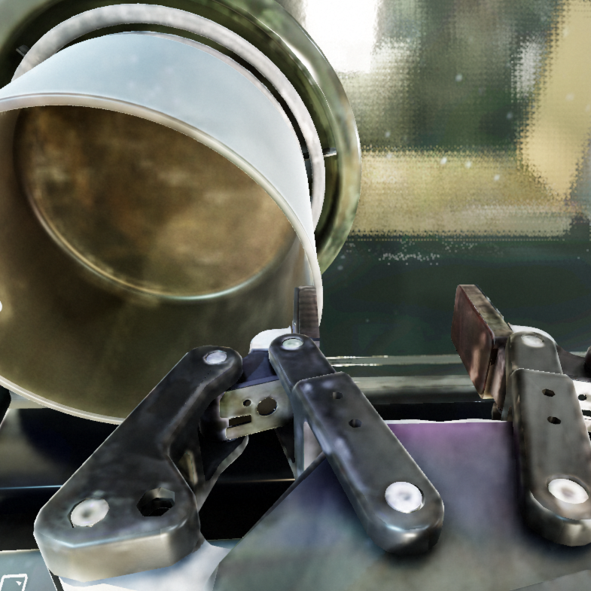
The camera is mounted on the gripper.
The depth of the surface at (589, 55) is 10.7 inches.
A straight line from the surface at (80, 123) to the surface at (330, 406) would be 10.0 inches long.
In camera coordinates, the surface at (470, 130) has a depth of 11.7 inches.
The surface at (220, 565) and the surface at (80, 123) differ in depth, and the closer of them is the surface at (220, 565).
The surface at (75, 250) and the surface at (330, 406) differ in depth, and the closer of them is the surface at (330, 406).
